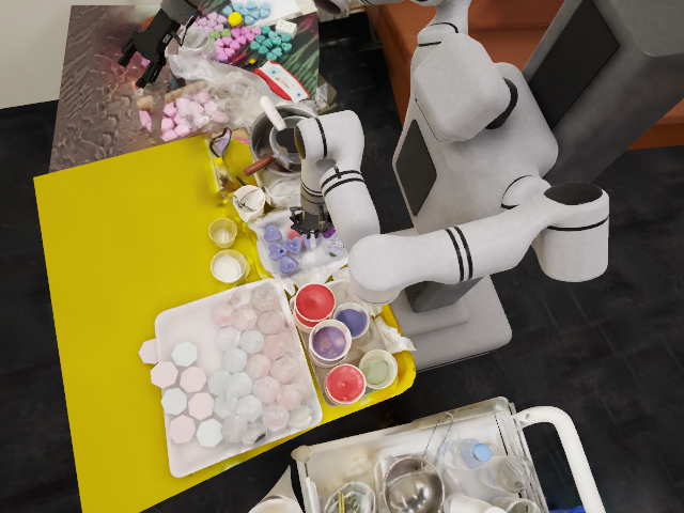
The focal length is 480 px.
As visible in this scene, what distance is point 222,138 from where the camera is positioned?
3.529ft

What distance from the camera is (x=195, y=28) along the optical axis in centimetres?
151.8

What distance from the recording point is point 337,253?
976mm

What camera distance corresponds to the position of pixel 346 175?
61.5cm

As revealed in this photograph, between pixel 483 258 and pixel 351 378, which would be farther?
pixel 351 378

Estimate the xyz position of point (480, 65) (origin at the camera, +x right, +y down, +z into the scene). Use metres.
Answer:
(0.171, -0.236, 0.594)

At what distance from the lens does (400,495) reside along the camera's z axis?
3.437 feet

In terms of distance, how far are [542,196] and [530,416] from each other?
0.578 metres

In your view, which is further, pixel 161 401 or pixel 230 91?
pixel 230 91

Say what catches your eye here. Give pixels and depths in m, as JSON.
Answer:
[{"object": "pale pink faceted block", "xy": [242, 299], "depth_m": 0.938}, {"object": "big white tray", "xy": [172, 321], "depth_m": 0.918}]

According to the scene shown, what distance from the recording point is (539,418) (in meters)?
0.980

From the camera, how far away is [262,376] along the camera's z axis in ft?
2.933

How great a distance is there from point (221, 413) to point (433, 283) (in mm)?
729

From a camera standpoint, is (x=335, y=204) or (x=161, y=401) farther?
(x=161, y=401)

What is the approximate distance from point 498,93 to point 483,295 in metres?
1.195

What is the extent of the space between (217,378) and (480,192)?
563 millimetres

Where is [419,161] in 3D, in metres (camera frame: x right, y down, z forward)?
(0.132, -0.161, 0.817)

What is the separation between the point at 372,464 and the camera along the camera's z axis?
42.03 inches
